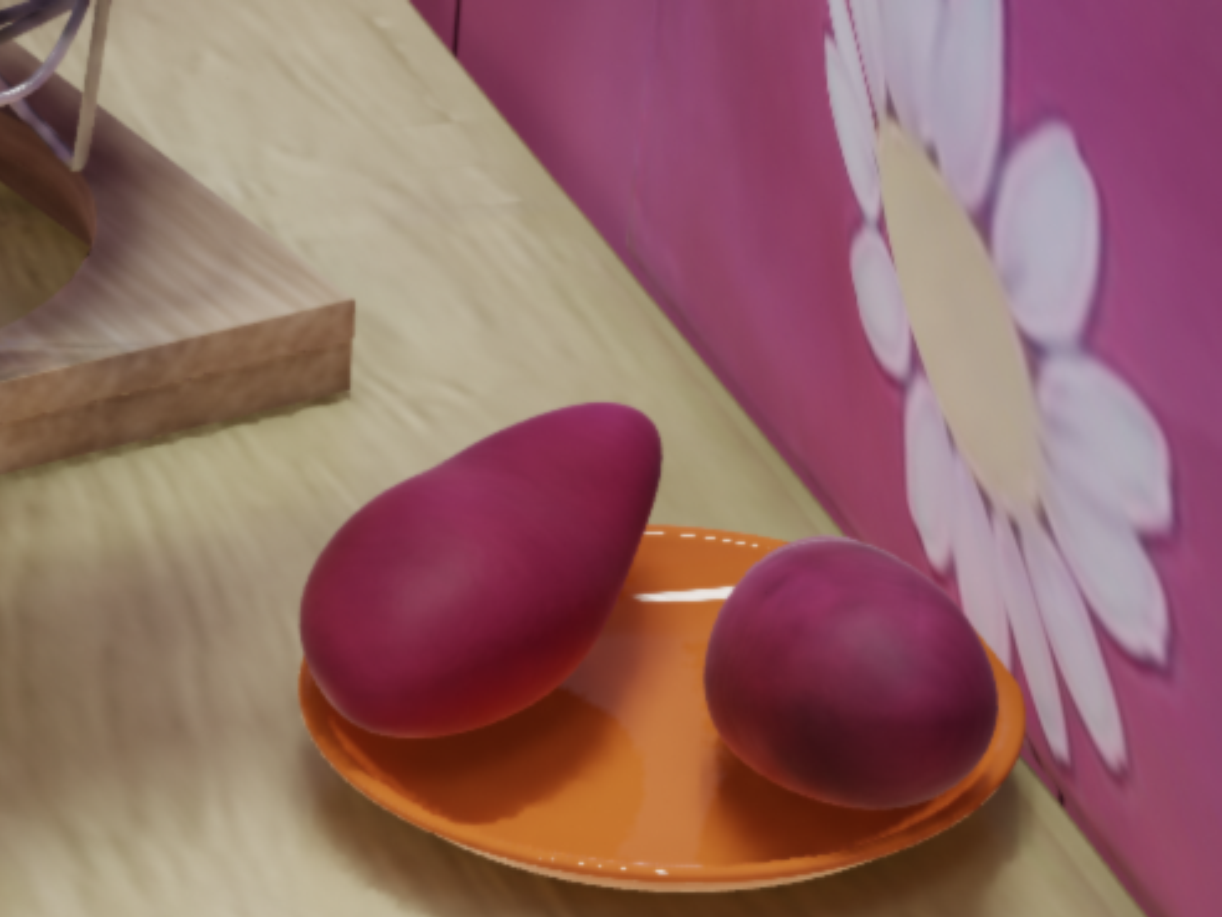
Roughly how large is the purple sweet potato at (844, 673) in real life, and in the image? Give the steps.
Real size ≈ 6.5 cm
Opposite edges: (719, 611), (988, 746)
Apparent size = √((988 - 719)² + (746 - 611)²) = 301 px
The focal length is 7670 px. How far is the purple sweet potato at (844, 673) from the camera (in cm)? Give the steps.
Depth = focal length · real size / apparent size = 7670 · 6.5 / 301 = 165.6 cm
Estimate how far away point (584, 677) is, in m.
1.648
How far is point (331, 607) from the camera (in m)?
1.585
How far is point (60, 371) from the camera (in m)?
1.736
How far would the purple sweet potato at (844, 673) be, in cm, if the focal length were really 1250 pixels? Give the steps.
Depth = focal length · real size / apparent size = 1250 · 6.5 / 301 = 27.0 cm
